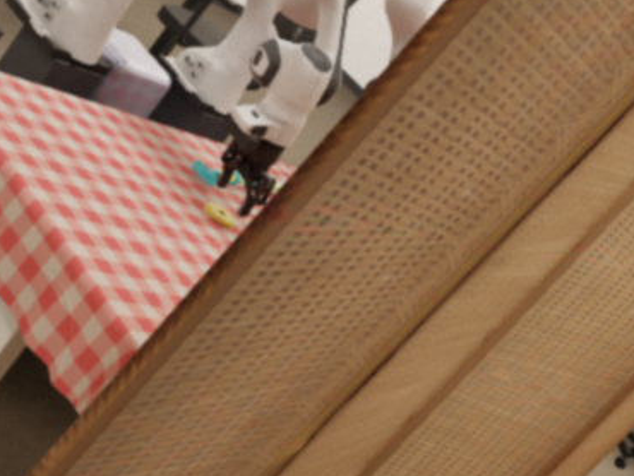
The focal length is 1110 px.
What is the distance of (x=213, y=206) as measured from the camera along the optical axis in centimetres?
212.6

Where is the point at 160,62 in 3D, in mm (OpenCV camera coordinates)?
(-392, -438, 2747)

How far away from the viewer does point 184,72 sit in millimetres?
2736

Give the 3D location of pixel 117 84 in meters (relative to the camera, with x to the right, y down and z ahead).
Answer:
(-0.453, -0.347, 2.491)

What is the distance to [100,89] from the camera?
2481 mm

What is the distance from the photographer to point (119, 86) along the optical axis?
2499 mm

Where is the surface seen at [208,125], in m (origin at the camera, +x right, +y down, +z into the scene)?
(-0.268, -0.276, 2.718)

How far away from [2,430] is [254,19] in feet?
3.633

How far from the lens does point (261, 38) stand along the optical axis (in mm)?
2656

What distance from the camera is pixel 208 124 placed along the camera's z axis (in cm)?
271.3

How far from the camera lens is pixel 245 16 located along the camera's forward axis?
2655 mm

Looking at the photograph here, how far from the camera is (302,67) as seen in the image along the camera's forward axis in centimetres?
196.1

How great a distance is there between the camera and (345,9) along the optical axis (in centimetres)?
210.2
